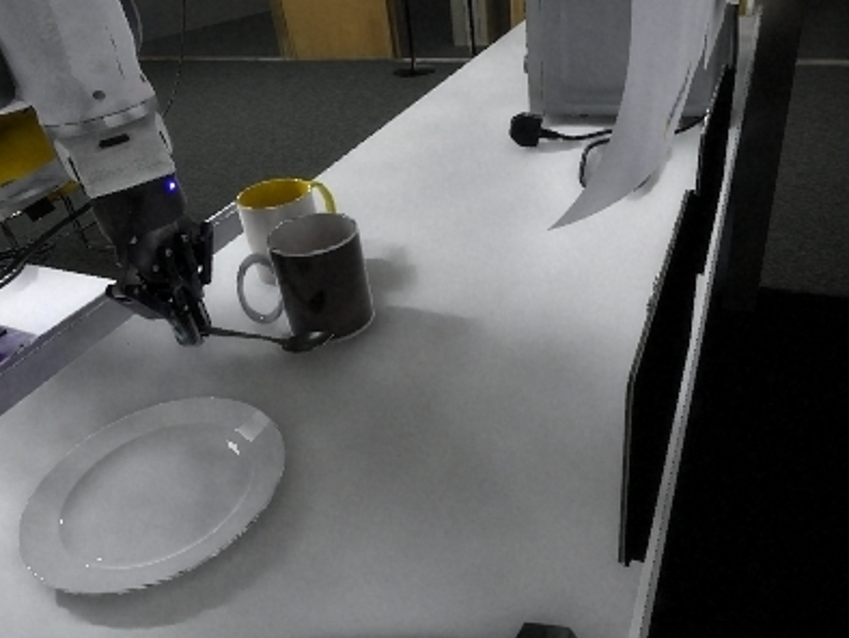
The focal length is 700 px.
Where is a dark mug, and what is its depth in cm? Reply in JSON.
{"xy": [330, 242], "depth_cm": 71.3}
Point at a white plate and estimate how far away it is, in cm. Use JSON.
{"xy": [145, 490], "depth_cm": 53.3}
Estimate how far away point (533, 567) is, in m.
0.447
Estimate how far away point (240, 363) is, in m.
0.669
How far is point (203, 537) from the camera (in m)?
0.483
